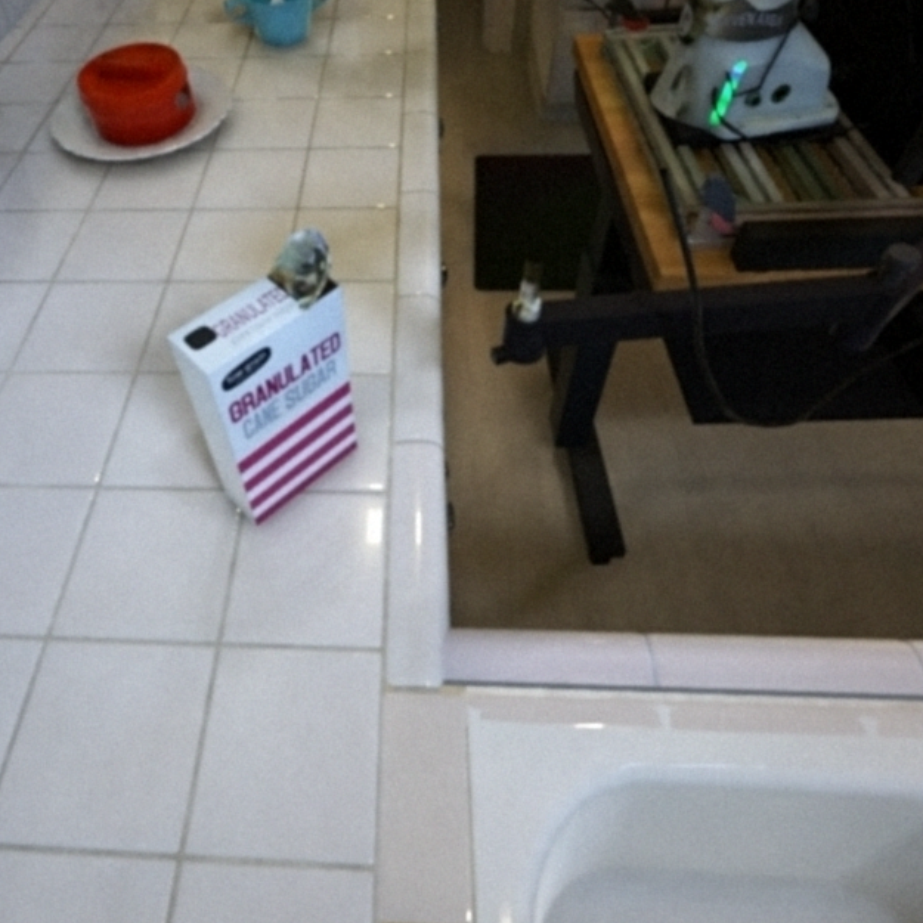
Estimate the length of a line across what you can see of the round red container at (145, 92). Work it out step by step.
Physical size ≈ 11.5 cm
Endpoints: (87, 108), (188, 81)
Apparent size = √((188 − 87)² + (108 − 81)²) = 105 px
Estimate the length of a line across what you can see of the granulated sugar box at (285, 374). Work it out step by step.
Physical size ≈ 10.0 cm
Endpoints: (194, 409), (346, 352)
Apparent size = √((346 − 194)² + (409 − 352)²) = 162 px
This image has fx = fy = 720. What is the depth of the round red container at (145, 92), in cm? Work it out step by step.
Depth = focal length × physical size ÷ apparent size = 720 × 11.5 ÷ 105 = 78.9 cm
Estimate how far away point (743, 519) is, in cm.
150.4
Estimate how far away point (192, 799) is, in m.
0.395
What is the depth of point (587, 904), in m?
0.498
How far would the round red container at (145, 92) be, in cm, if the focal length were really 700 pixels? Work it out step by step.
Depth = focal length × physical size ÷ apparent size = 700 × 11.5 ÷ 105 = 76.7 cm
